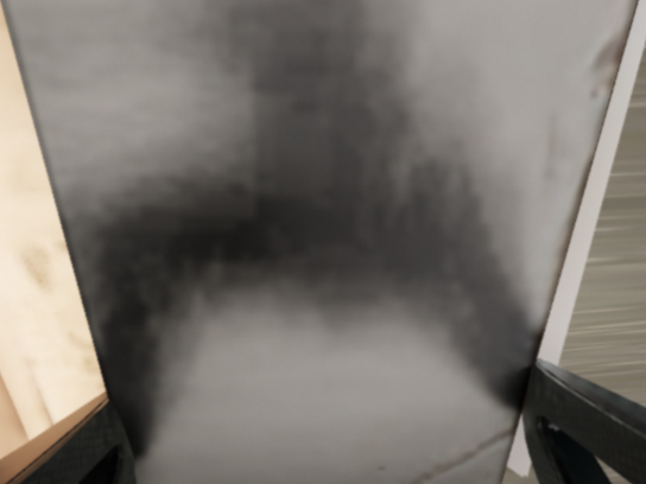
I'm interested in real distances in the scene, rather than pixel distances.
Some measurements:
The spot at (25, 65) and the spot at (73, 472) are sixty-seven millimetres apart.
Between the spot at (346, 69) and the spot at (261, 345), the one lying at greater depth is the spot at (261, 345).
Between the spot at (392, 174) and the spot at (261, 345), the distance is forty-three millimetres.
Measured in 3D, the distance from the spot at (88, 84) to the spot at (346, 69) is thirty-nine millimetres.
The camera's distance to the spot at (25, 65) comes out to sixty millimetres.
